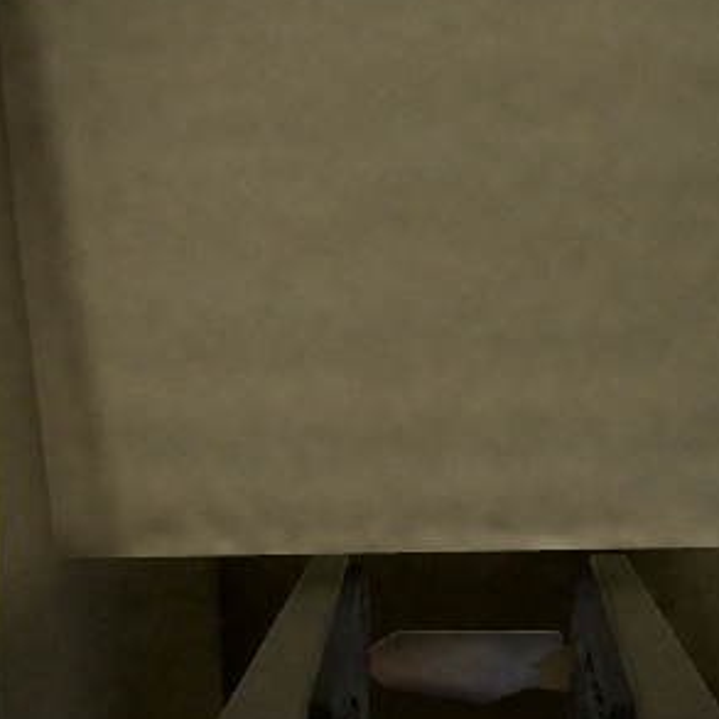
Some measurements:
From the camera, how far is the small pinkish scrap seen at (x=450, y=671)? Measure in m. Roughly 0.165 m
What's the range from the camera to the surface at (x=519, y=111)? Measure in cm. Roughly 13.6 cm
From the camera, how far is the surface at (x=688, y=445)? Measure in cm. Roughly 14.7 cm
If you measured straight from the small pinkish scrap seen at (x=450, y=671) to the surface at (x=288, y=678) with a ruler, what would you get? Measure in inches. Roughly 1.6 in
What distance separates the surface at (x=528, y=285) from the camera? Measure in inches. Roughly 5.6 in
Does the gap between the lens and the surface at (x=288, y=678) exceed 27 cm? Nope
